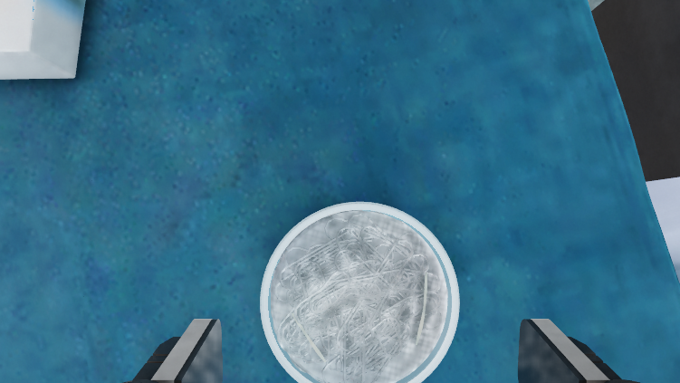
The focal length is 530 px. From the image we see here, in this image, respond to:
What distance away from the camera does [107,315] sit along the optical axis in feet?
0.644

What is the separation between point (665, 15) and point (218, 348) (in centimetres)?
34.4

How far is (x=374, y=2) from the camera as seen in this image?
206mm

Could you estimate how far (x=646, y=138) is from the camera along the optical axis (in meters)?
0.379

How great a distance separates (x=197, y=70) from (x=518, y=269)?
144 millimetres

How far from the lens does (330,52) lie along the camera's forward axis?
0.671 feet

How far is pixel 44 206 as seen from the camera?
198 mm

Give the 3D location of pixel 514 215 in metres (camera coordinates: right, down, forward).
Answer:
(0.067, 0.009, 0.202)

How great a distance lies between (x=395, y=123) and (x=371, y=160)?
17mm

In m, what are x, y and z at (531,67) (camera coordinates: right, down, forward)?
(0.074, -0.048, 0.205)

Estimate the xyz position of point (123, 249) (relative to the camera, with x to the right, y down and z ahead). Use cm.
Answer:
(-8.1, 2.2, 19.8)

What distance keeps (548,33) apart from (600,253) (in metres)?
0.087

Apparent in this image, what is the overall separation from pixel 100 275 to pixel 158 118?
6.3cm

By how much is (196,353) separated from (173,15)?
13.5 cm

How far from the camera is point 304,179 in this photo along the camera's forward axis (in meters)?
0.201

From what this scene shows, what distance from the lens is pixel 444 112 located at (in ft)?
0.668

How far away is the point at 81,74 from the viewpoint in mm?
202

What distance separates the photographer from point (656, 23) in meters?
0.347
